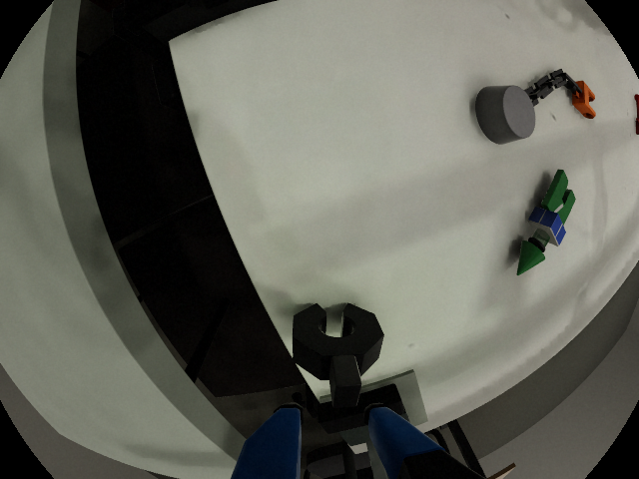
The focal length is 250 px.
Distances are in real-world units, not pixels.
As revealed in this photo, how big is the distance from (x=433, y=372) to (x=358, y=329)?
0.354ft

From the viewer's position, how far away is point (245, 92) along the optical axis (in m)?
0.097

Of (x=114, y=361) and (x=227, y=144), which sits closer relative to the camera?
(x=227, y=144)

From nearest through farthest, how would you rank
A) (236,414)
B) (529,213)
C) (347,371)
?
1. (347,371)
2. (529,213)
3. (236,414)

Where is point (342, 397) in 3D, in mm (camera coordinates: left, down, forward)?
(-9, 59, 79)

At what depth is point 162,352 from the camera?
17.9cm

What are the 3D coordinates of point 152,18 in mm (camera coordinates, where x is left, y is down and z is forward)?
(76, -101, 60)

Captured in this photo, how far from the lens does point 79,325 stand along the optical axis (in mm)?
131

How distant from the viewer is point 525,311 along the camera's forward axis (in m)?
0.152

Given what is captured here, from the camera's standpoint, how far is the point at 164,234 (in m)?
0.568

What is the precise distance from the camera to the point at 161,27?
6.9 centimetres

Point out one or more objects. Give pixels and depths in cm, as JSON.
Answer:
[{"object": "black octagonal ring", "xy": [363, 344], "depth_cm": 9.8}, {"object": "green blue toy", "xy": [555, 219], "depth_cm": 10.3}, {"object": "grey cylinder", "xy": [514, 111], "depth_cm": 8.6}]

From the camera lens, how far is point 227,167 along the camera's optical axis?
10.8 cm

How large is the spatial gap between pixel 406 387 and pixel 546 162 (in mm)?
196

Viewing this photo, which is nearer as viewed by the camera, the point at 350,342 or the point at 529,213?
the point at 350,342

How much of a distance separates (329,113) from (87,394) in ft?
1.281

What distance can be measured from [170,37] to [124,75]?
647 mm

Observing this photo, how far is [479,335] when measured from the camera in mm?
152
